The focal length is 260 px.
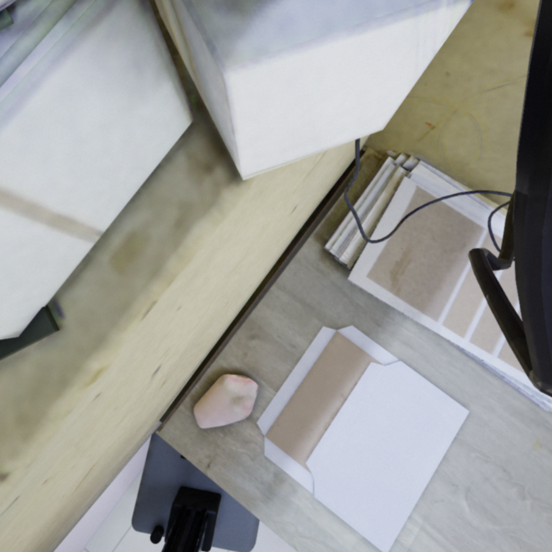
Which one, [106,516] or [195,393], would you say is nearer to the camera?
[195,393]

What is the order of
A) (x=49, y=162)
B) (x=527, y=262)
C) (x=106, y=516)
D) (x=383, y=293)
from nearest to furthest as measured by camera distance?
1. (x=527, y=262)
2. (x=49, y=162)
3. (x=383, y=293)
4. (x=106, y=516)

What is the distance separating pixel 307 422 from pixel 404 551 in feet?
0.802

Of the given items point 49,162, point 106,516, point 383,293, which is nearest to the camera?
point 49,162

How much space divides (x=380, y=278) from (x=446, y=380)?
0.730 ft

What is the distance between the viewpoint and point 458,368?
0.469 meters

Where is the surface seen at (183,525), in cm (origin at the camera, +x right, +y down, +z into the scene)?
(-29.2, 78.6, 87.0)

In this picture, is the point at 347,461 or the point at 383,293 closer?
the point at 383,293

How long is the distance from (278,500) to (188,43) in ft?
1.857

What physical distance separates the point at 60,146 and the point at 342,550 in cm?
61.8

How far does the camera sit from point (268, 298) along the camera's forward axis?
0.470 meters

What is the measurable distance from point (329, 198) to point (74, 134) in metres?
0.501

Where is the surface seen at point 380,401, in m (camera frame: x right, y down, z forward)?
(0.177, 0.209, 0.454)

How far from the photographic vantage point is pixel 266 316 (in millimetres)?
467

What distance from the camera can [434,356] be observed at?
469 mm

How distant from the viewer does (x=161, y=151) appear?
0.090m

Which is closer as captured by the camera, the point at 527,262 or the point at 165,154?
the point at 527,262

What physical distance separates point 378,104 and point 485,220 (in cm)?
48.0

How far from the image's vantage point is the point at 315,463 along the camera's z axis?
1.454 ft

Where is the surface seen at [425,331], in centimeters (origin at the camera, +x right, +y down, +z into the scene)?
(26.5, 9.6, 47.3)

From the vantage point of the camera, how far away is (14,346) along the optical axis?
85mm

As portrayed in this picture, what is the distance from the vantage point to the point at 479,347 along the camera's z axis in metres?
0.417

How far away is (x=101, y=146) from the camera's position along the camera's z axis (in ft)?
0.224
